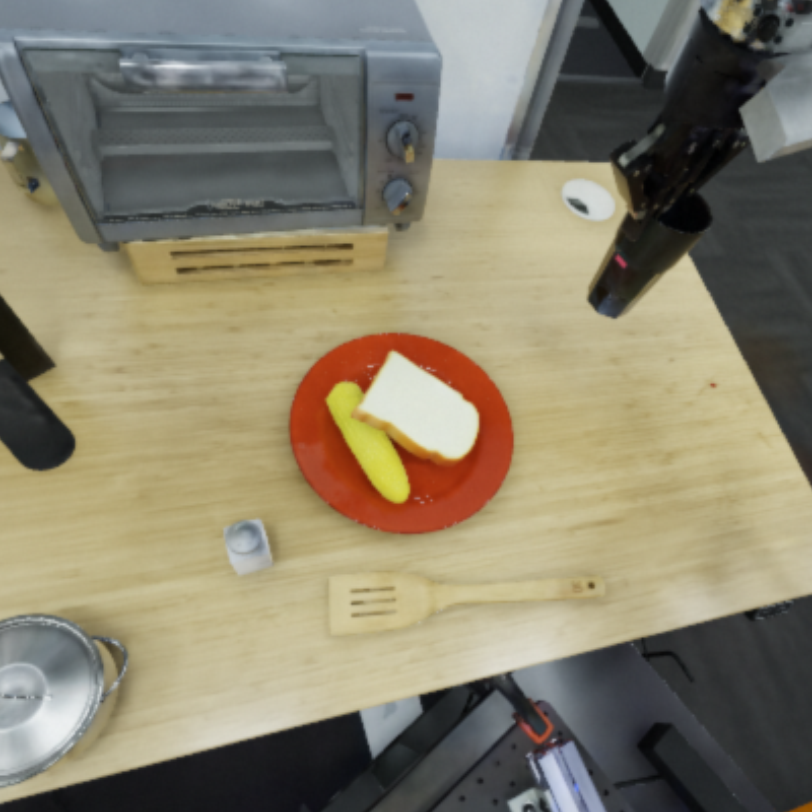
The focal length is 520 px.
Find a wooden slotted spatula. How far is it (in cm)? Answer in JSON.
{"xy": [411, 589], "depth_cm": 53.6}
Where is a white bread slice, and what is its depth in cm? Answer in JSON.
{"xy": [398, 404], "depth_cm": 56.9}
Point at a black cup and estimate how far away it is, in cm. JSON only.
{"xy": [624, 264], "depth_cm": 53.3}
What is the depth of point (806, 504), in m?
0.687
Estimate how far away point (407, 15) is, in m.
0.530
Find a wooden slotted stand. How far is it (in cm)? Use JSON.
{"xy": [372, 254], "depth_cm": 68.0}
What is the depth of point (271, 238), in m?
0.616
